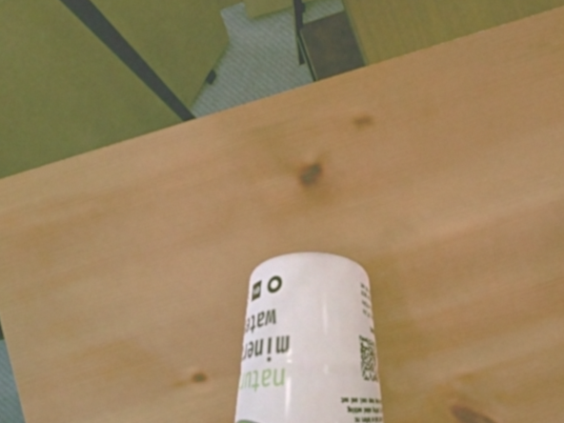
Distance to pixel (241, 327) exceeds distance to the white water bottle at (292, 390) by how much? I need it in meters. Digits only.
0.110
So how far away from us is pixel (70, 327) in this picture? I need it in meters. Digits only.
0.224
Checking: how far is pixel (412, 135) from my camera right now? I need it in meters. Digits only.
0.217
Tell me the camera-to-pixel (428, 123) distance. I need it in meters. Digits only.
0.217
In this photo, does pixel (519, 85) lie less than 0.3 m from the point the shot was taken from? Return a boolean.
true
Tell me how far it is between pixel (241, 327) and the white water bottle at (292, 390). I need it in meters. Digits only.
0.116
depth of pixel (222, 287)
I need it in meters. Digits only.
0.215
